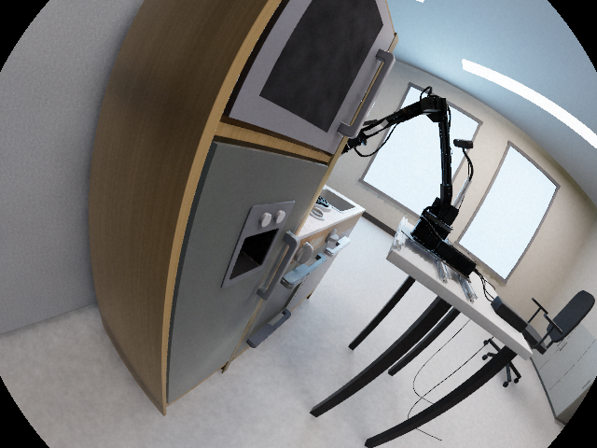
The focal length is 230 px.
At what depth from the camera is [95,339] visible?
0.496m

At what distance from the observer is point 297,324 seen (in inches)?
41.93

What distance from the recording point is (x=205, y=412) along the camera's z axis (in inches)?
20.15

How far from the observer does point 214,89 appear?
143 mm

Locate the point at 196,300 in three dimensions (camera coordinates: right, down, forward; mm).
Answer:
(-137, 102, 277)

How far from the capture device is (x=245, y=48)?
131 mm

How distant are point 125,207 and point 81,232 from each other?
438 millimetres

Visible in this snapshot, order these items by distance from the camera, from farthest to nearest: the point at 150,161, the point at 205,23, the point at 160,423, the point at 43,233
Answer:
1. the point at 160,423
2. the point at 43,233
3. the point at 150,161
4. the point at 205,23

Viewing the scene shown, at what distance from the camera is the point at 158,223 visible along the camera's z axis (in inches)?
7.87

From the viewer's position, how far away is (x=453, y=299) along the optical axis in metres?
0.385

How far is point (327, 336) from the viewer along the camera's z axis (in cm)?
107.2

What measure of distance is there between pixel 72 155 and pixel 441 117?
85.9 cm

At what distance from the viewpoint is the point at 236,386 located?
646 millimetres

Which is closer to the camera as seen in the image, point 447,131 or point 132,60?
point 132,60

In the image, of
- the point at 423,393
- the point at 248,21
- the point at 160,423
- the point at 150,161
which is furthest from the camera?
the point at 423,393

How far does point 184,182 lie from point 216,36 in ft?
0.415

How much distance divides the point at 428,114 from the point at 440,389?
1445 millimetres

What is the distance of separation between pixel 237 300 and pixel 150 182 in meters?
0.272

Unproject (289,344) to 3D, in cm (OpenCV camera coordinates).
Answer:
(-3.9, 53.7, 92.9)

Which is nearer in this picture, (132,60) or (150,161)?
(150,161)

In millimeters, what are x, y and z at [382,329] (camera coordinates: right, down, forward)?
(540, 671, 1305)

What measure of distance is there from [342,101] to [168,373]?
1.822 feet
